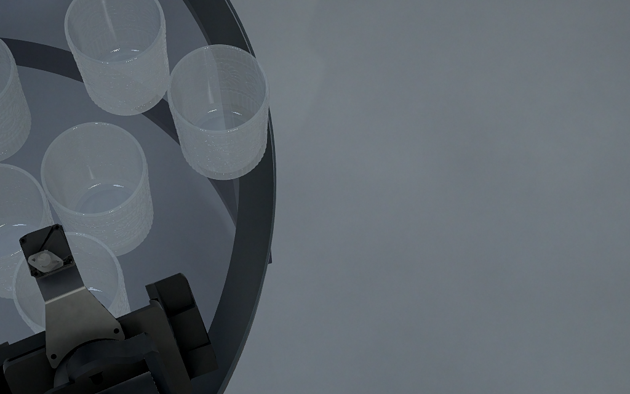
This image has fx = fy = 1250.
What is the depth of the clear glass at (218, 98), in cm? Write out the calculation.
True span ≈ 11.3 cm
Edges: (218, 44), (218, 179)
Span in pixels = 179 - 44 = 135 px
Distance = focal length * true span / span in pixels = 1250 * 11.3 / 135 = 104.6 cm
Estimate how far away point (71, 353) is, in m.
0.752
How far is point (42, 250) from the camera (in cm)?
72.5
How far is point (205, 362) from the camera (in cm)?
80.4
